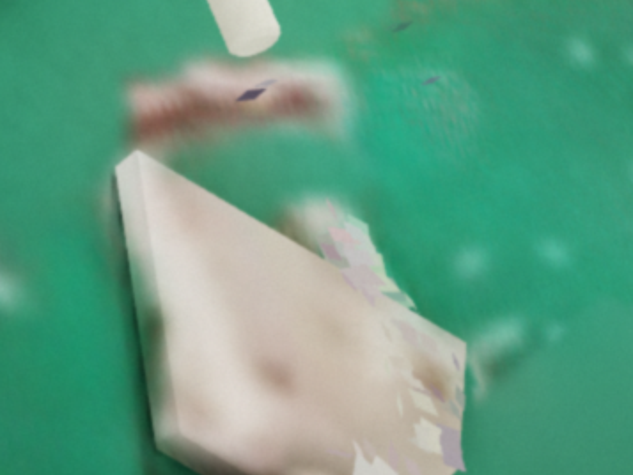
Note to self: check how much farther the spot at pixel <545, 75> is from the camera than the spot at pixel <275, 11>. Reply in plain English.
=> Something like 1.4in.
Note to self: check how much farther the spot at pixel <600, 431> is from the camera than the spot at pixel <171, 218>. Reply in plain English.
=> Something like 1.6in.
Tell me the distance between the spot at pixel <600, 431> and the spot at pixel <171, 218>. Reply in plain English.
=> Approximately 2.8in.
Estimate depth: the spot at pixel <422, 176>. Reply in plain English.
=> Roughly 7.4in from the viewpoint.
